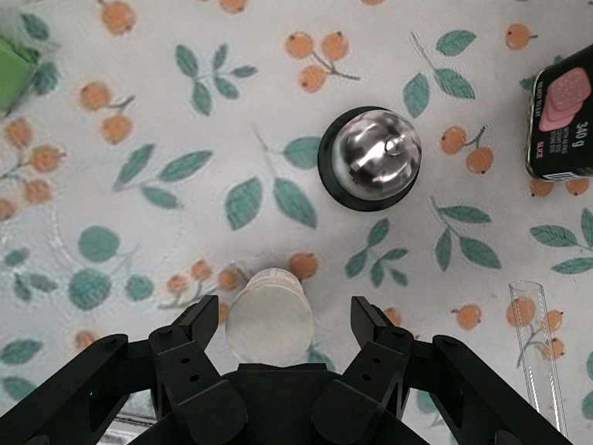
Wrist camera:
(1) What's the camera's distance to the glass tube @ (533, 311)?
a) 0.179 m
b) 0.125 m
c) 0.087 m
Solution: a
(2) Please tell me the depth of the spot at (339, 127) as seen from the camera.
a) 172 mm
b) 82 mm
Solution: a
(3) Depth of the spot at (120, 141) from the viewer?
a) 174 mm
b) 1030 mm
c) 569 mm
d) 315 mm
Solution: a
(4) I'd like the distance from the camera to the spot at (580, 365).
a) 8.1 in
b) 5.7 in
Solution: a
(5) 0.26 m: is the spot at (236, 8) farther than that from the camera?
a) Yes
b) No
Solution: b
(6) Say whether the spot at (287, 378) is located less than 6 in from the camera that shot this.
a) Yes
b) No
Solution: a
